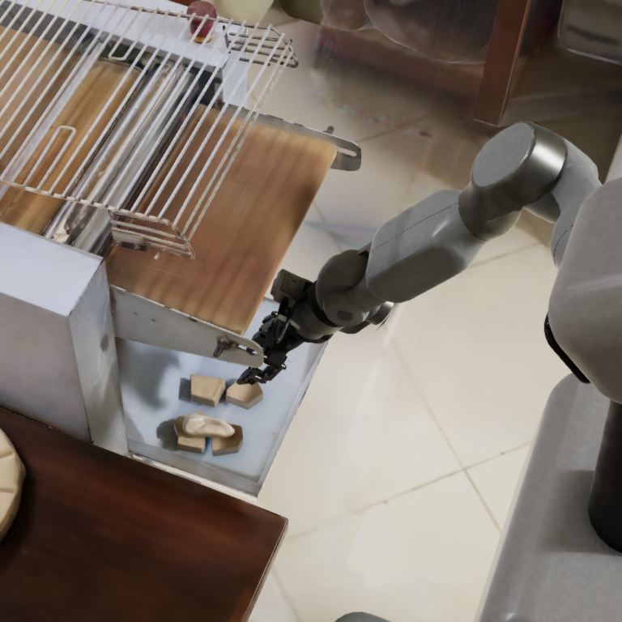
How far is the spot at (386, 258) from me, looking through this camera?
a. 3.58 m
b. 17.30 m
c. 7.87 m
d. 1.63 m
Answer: d.
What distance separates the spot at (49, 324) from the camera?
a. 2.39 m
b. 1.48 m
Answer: b.
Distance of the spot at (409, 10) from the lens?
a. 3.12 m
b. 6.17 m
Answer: a.
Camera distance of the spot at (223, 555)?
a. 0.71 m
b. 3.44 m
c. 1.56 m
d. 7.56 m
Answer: c.
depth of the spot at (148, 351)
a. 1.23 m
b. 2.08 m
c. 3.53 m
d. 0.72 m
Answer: b.
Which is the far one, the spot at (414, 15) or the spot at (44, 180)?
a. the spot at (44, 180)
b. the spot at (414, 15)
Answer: b.
